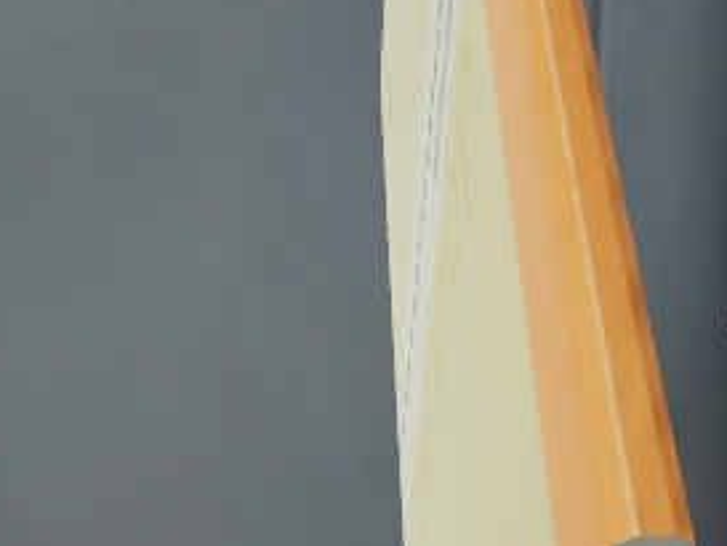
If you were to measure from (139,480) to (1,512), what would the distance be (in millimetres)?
42

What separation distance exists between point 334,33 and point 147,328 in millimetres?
97

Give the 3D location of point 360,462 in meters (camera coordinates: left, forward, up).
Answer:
(0.001, 0.387, -0.055)

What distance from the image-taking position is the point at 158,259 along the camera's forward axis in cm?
37.0

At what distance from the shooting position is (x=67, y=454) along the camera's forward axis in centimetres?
38.2

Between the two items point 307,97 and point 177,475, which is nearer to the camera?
point 307,97

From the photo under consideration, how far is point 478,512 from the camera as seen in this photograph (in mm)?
92

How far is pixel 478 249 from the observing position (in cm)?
9.3

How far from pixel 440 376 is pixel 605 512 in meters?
0.066

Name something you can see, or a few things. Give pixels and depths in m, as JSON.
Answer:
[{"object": "yellow notebook", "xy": [509, 304], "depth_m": 0.078}]

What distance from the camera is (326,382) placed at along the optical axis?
1.248 ft

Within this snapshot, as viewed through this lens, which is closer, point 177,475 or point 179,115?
point 179,115

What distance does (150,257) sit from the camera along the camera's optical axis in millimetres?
370

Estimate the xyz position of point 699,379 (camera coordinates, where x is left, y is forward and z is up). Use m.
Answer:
(-0.095, 0.385, -0.031)

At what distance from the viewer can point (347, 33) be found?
35.8 centimetres

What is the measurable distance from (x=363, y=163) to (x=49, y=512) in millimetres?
137

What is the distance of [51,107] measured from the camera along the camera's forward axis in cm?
35.9

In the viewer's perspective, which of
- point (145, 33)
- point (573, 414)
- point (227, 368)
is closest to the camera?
point (573, 414)
